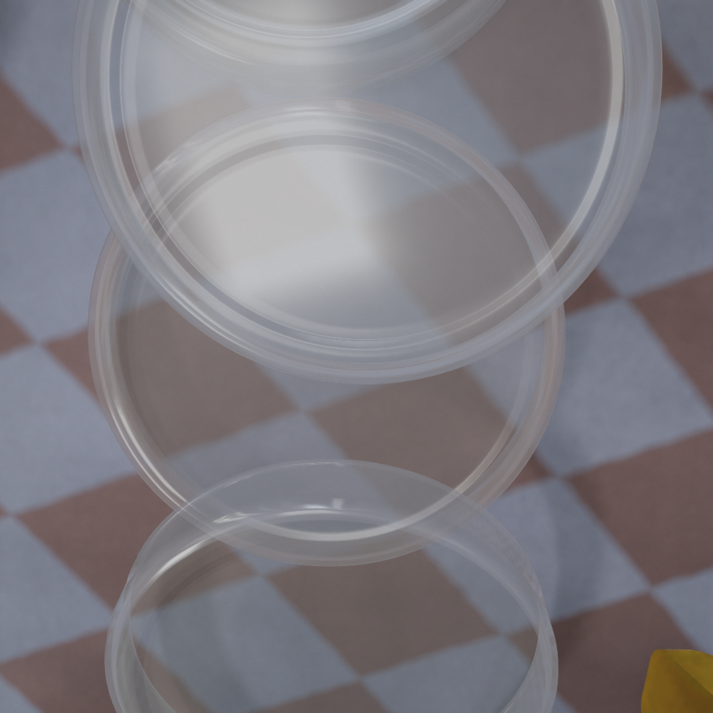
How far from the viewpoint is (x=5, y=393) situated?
128 millimetres

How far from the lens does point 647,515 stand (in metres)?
0.13

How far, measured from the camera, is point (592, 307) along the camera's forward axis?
0.12 m

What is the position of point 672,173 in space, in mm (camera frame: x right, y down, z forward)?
(57, -33, 116)

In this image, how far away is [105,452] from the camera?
13.0 centimetres

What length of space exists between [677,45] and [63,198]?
4.48 inches

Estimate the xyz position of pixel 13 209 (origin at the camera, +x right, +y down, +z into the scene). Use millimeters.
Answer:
(-64, -27, 120)

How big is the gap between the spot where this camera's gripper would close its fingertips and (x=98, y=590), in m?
0.07

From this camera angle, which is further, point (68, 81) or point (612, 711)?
point (612, 711)

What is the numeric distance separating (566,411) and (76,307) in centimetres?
9.8

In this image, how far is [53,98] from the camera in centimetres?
11.5

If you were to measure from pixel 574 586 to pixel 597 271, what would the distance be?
6.6 cm

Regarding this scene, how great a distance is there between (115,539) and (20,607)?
0.090 ft

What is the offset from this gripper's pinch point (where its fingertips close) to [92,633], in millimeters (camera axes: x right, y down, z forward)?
(-51, 15, 49)

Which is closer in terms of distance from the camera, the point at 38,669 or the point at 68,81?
the point at 68,81

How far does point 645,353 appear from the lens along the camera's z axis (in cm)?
12.4

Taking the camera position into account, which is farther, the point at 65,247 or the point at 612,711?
the point at 612,711

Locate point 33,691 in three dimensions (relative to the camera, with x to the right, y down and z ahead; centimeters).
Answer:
(-7.2, 7.5, 14.3)

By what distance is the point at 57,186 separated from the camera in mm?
119

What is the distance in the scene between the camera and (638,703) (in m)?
0.14

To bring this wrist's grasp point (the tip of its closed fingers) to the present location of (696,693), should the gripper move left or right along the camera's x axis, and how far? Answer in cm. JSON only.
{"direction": "right", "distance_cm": 4.8}

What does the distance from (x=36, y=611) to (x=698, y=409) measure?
145 millimetres

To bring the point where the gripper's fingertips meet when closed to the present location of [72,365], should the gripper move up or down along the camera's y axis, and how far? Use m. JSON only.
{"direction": "up", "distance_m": 0.044}

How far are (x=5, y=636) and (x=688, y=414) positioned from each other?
0.15m

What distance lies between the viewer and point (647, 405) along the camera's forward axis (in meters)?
0.13
